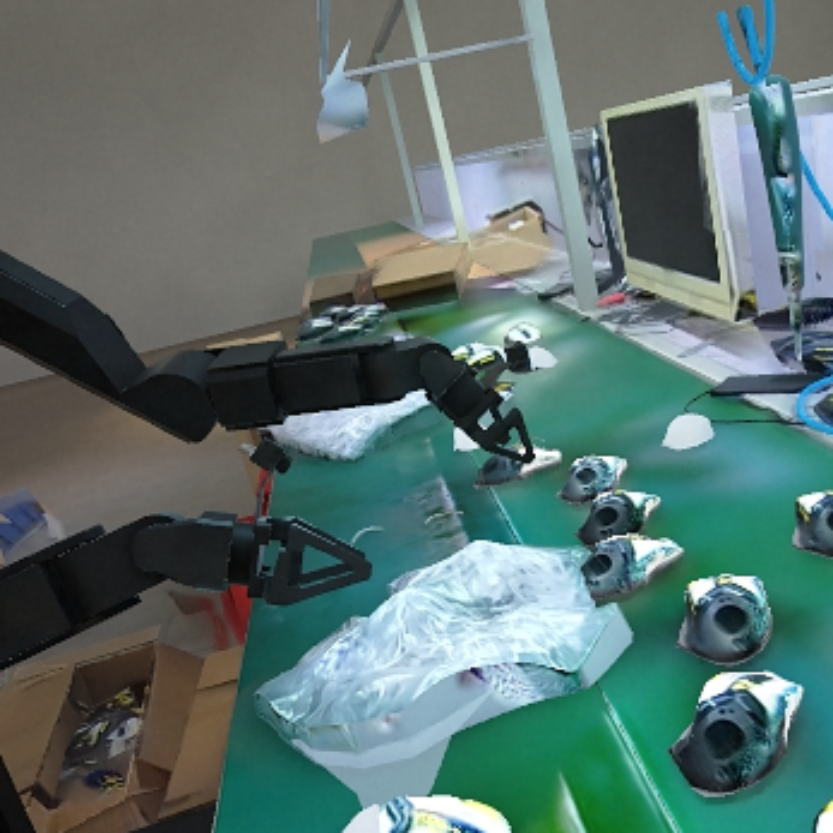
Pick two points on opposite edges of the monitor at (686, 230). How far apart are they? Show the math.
Real size ≈ 43.8 cm
Endpoints: (664, 96), (704, 337)
Size in pixels = √((704 − 664)² + (337 − 96)²) = 244 px
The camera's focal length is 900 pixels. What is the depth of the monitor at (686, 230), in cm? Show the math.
Depth = focal length × real size / size in pixels = 900 × 43.8 / 244 = 161.6 cm
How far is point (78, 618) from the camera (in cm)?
77.8
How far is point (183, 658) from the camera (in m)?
2.09
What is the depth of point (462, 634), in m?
0.78
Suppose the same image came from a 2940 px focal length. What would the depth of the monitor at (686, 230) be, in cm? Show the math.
Depth = focal length × real size / size in pixels = 2940 × 43.8 / 244 = 527.8 cm
